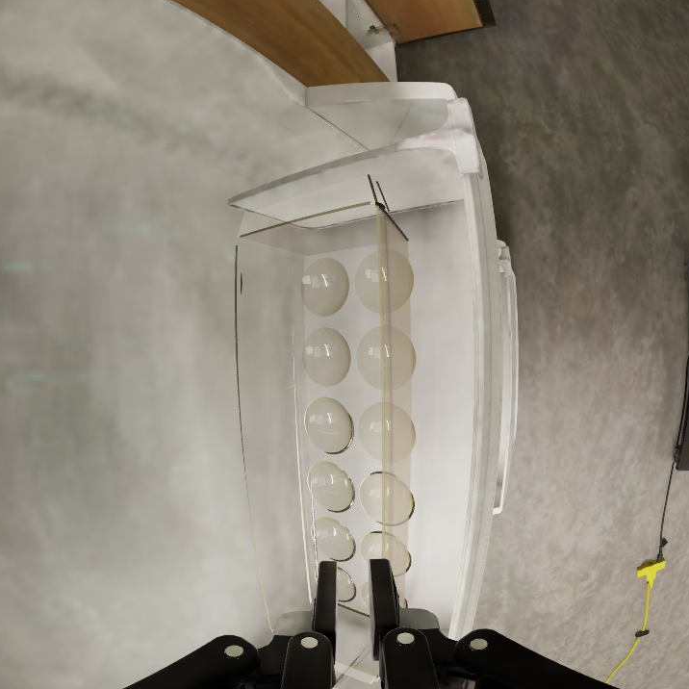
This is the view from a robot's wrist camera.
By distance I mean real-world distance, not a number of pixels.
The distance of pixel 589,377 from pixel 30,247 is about 115.7cm.
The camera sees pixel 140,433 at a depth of 17.6cm.
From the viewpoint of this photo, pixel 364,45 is 106.3cm away.
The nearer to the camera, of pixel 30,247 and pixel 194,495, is pixel 30,247.
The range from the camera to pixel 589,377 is 85.3cm.
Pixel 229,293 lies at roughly 23.6cm from the camera.
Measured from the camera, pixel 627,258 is 76.7cm away.
